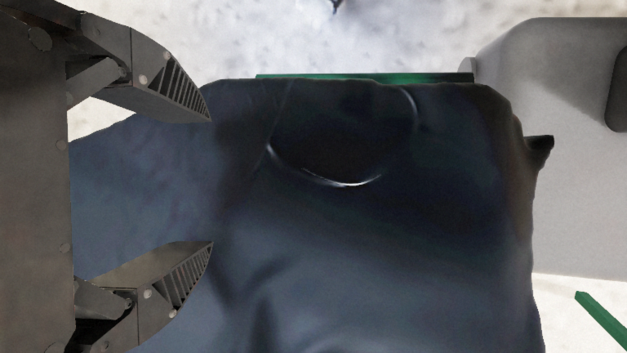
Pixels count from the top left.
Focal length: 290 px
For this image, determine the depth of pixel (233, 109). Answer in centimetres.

approx. 20.7cm

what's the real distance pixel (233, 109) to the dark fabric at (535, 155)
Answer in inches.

approx. 9.5in

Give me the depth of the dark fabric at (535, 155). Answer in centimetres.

approx. 23.3cm

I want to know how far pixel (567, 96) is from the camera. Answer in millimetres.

approx. 465mm

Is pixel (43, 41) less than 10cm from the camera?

yep

